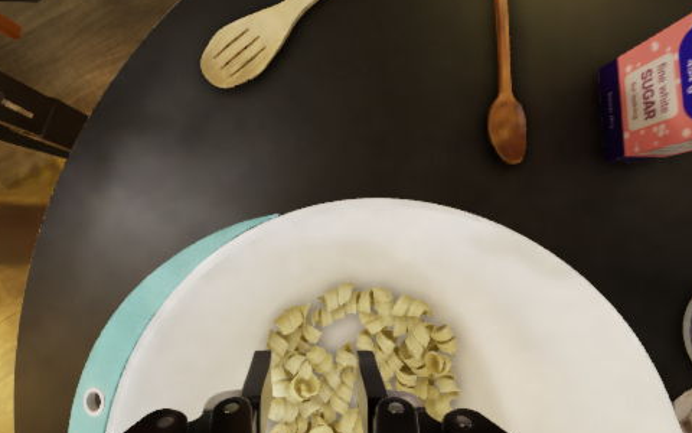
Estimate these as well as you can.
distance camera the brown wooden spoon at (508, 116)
37.4 cm
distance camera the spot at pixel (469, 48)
38.0 cm
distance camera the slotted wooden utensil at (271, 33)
35.4 cm
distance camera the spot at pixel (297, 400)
30.9 cm
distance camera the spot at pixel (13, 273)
102.8 cm
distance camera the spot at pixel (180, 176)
34.7 cm
